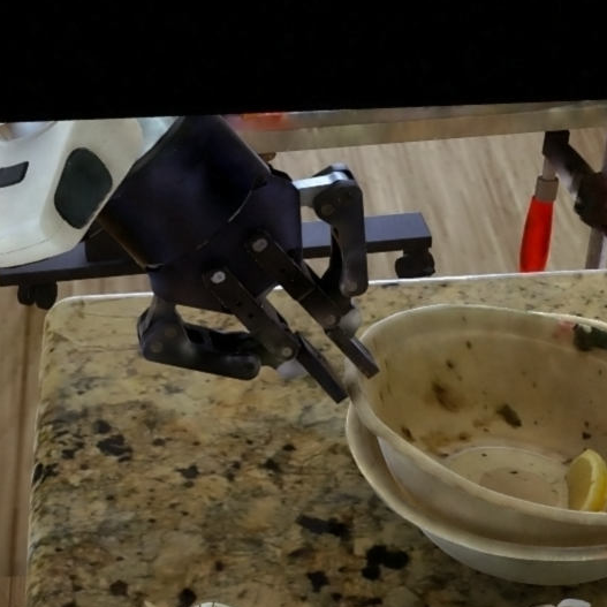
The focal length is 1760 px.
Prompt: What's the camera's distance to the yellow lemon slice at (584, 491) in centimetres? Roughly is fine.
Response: around 92 centimeters

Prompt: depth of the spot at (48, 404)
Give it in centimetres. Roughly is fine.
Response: around 103 centimeters

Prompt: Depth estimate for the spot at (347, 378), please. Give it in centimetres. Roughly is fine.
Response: around 89 centimeters

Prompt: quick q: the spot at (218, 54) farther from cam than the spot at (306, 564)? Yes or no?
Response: no

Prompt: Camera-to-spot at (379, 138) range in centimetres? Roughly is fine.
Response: around 132 centimeters

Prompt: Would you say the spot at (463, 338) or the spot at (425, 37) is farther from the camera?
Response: the spot at (463, 338)

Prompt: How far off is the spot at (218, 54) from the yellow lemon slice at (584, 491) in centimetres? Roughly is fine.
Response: around 64 centimeters

